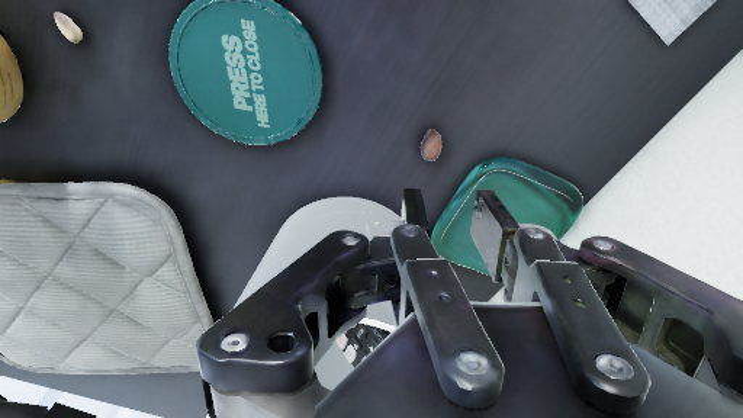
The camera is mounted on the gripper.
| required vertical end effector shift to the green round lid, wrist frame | 0.03m up |
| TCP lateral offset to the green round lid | 0.11m left |
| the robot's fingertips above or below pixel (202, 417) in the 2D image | above |
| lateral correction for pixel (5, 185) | 0.28m left |
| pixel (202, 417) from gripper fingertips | 0.43m |
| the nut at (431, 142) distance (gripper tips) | 0.09m |
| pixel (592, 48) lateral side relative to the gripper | right |
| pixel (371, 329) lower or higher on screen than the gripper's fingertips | lower |
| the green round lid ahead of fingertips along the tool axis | 0.09m |
